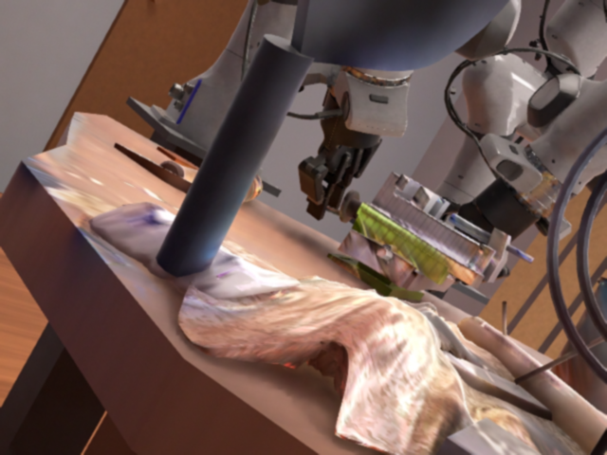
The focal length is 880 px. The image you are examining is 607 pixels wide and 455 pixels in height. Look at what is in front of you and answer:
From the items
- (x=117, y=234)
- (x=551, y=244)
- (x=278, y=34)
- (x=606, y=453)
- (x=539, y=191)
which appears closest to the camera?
(x=551, y=244)

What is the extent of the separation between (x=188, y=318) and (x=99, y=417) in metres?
1.018

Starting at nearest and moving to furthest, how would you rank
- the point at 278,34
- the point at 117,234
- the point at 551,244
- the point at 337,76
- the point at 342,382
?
the point at 551,244 < the point at 342,382 < the point at 117,234 < the point at 337,76 < the point at 278,34

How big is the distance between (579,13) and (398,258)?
716 mm

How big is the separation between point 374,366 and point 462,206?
2.306 feet

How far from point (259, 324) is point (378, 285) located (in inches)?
20.13

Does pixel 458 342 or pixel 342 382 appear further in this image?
pixel 458 342

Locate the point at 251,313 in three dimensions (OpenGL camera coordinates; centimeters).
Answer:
(-2.9, -4.9, -50.2)

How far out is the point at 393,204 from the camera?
1.010 m

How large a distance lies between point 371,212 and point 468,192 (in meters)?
0.554

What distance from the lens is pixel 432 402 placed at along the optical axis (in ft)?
1.688

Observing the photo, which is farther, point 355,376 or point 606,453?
point 606,453

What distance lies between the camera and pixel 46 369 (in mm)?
1356

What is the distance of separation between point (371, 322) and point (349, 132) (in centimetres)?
50.0

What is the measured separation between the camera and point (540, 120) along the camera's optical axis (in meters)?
1.124

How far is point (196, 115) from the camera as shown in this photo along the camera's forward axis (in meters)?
1.279

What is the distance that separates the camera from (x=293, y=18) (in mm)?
1263

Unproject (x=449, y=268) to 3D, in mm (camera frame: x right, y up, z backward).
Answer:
(160, -45, -967)

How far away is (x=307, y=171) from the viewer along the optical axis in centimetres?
100.8

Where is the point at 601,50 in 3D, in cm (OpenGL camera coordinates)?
(49.6, 29.4, -146.6)

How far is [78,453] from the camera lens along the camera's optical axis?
1.409 meters

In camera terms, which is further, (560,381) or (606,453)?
(560,381)

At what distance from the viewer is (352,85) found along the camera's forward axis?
0.937 m
